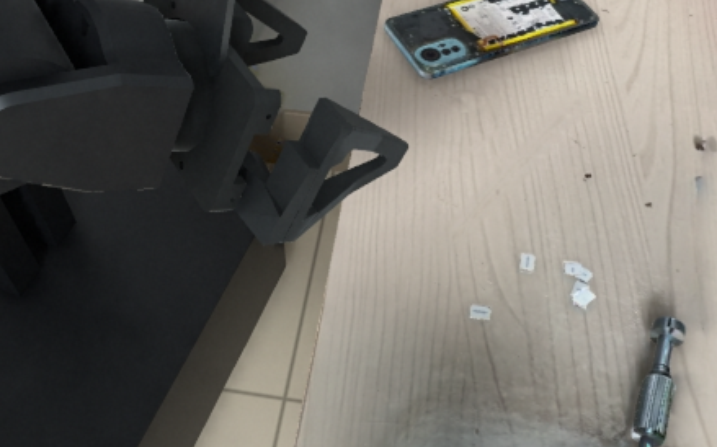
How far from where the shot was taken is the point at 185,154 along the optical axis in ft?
1.088

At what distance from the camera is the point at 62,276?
103.8 centimetres

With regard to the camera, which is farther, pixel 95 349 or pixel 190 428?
pixel 190 428

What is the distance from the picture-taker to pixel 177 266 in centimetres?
105.5

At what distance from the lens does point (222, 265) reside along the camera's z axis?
1.060 m

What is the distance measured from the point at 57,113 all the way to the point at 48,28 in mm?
41

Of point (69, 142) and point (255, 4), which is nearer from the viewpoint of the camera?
point (69, 142)

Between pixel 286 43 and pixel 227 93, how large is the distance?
0.406 feet

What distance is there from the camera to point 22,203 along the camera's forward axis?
1.003 m

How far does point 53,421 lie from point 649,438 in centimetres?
75.7

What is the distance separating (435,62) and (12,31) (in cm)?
37.6

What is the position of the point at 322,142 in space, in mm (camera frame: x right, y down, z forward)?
(-16, -33, 305)

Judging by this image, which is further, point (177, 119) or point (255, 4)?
point (255, 4)

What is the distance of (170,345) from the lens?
977 mm

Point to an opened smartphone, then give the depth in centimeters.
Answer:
[484, 17], 61.9 centimeters

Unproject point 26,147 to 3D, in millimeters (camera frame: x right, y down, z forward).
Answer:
(-119, -27, 259)

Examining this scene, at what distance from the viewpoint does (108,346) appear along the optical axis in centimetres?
97.2

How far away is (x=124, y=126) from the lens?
27.7cm
